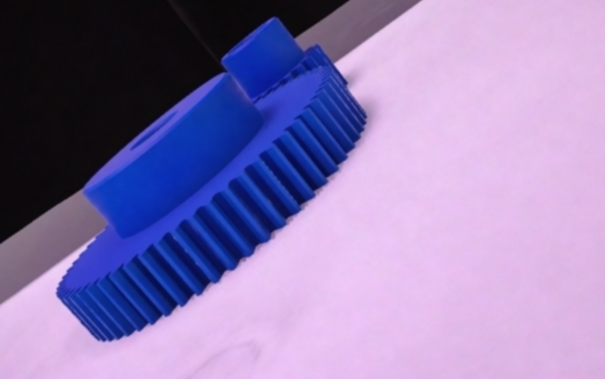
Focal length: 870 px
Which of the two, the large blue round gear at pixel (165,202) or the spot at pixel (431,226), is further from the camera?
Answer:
I think the large blue round gear at pixel (165,202).
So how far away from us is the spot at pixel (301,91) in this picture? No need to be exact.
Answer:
Approximately 15 cm.
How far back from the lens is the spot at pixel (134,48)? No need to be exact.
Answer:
Looks like 94 cm.
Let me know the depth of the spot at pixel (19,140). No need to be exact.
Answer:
92 cm or so.
